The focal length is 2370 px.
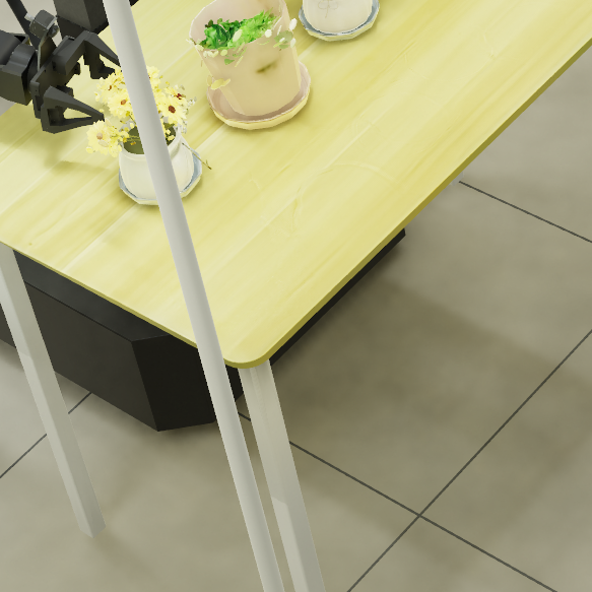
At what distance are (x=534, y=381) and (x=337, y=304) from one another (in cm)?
37.2

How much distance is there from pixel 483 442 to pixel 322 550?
0.307m

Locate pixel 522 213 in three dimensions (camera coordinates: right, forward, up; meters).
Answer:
(0.377, 3.947, 0.137)

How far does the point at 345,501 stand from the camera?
3.585 metres

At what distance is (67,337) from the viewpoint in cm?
369.9

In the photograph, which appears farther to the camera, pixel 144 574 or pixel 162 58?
pixel 144 574

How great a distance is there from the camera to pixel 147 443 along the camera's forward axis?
3.726m

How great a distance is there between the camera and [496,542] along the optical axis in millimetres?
3487

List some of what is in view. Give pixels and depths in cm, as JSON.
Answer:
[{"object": "pink pot", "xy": [252, 63], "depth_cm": 300.3}]

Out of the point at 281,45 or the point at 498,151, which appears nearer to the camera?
the point at 281,45

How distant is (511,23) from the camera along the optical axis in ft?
10.317

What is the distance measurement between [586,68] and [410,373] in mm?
753

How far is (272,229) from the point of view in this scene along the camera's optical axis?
294.4 centimetres

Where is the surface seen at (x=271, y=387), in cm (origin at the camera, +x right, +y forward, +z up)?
(-3.0, 292.5, -11.3)

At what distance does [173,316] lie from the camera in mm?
2868

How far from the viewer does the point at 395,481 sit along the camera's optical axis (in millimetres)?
3595

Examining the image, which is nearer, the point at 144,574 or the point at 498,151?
the point at 144,574

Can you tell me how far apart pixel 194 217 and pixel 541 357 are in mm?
921
